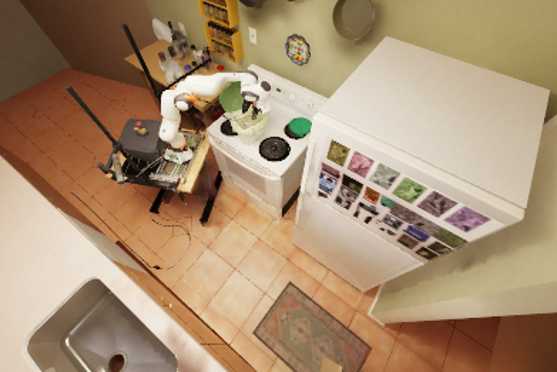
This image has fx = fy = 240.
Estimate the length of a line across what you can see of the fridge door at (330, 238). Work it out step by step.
True size ≈ 72.6 cm
Edges: (295, 217), (393, 277)
Size in pixels = √((393 − 295)² + (277 − 217)²) = 115 px
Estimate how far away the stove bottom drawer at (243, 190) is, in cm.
253.0
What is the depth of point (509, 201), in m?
0.77
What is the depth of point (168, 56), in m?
2.45
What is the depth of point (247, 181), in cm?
224.1
